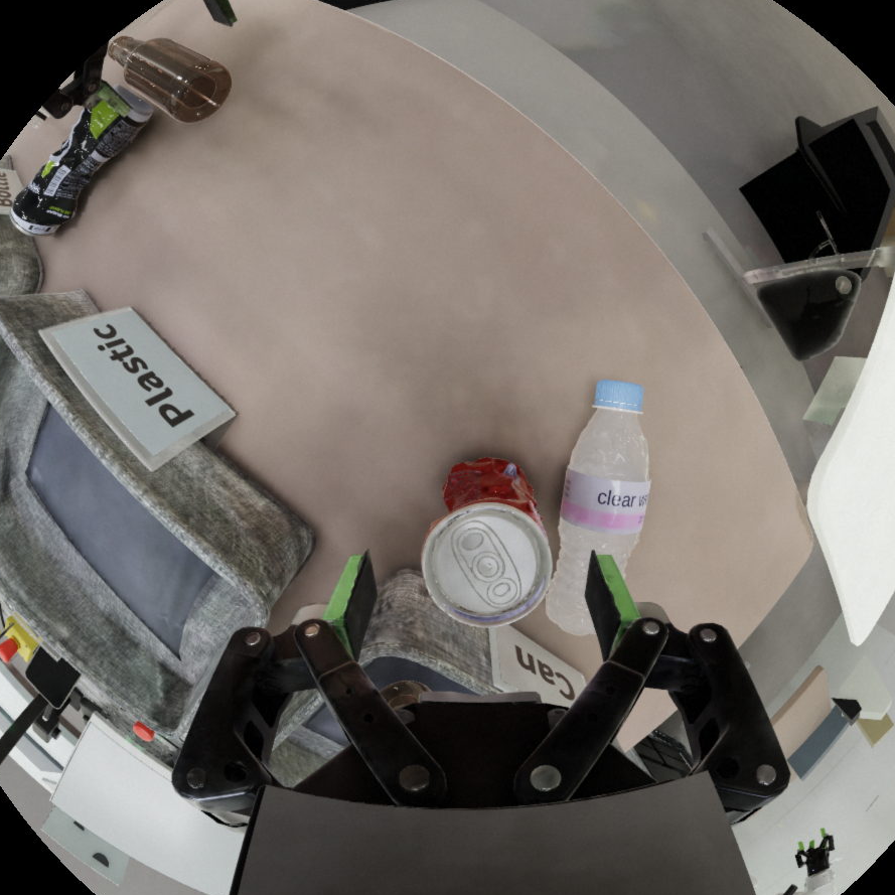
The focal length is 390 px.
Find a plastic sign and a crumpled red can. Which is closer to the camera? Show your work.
Plastic sign: at (142, 367), depth ≈ 16.7 cm
Crumpled red can: at (492, 549), depth ≈ 14.4 cm
Depths: 14.4 < 16.7
Closer: crumpled red can
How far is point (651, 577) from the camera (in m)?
0.30
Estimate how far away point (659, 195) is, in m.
1.02
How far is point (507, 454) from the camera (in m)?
0.25
